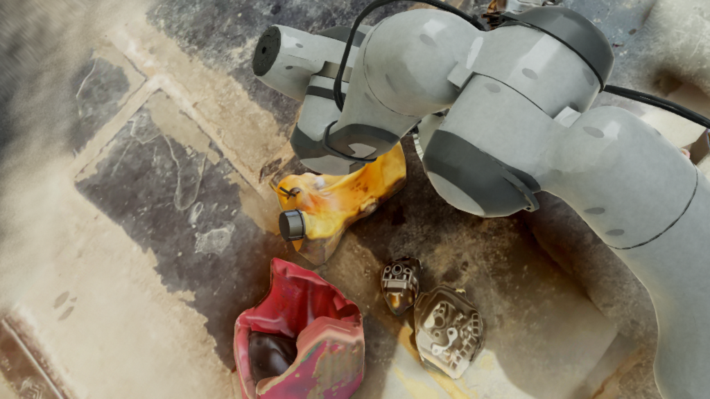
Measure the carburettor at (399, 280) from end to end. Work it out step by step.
Actual size ≈ 8.9 cm
Endpoints: (394, 313), (403, 255)
Size in the image = √((403 − 394)² + (313 − 255)²) = 59 px
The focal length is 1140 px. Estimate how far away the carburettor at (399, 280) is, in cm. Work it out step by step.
Distance from the camera = focal length × actual size ÷ size in the image = 1140 × 8.9 ÷ 59 = 172.0 cm
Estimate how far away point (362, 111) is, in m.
1.224
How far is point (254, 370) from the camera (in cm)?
172.3
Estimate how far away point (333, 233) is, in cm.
177.5
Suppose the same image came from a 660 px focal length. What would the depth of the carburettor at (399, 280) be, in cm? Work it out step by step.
Distance from the camera = focal length × actual size ÷ size in the image = 660 × 8.9 ÷ 59 = 99.6 cm
